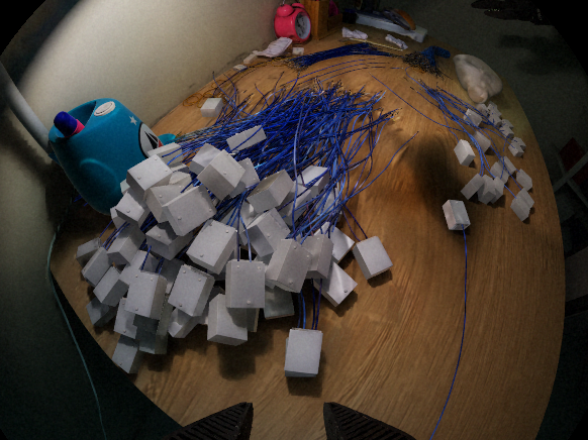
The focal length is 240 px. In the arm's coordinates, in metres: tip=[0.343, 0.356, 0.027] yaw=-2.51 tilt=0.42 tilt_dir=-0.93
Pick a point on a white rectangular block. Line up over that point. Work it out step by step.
White rectangular block: at (303, 360)
Where the gripper would land: (288, 380)
Error right in the image: about 0.012 m
Error up in the image: about 0.021 m
Image right, in the arm's axes = (cos(yaw), sin(yaw)) = (cos(-2.51), sin(-2.51)) = (-0.807, -0.590)
Image up, in the arm's axes = (-sin(yaw), cos(yaw)) = (0.590, -0.807)
Move = error right * image right + error up * image up = 0.012 * (-0.807, -0.590) + 0.021 * (0.590, -0.807) = (0.003, -0.024) m
Target = tip + move = (0.343, 0.356) + (0.003, -0.024) = (0.346, 0.332) m
Length of the move = sqrt(0.003^2 + (-0.024)^2) = 0.024 m
Lined up before moving (within 0.02 m)? 0.024 >= 0.02, so no
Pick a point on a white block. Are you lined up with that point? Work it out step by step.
White block: at (130, 202)
Where the gripper would land: (288, 380)
Error right in the image: about -0.130 m
Error up in the image: about 0.134 m
Image right, in the arm's axes = (cos(yaw), sin(yaw)) = (cos(-2.51), sin(-2.51)) = (-0.807, -0.590)
Image up, in the arm's axes = (-sin(yaw), cos(yaw)) = (0.590, -0.807)
Move = error right * image right + error up * image up = -0.130 * (-0.807, -0.590) + 0.134 * (0.590, -0.807) = (0.184, -0.031) m
Target = tip + move = (0.343, 0.356) + (0.184, -0.031) = (0.527, 0.325) m
Length of the move = sqrt(0.184^2 + (-0.031)^2) = 0.187 m
Lined up (within 0.02 m)? 0.187 >= 0.02, so no
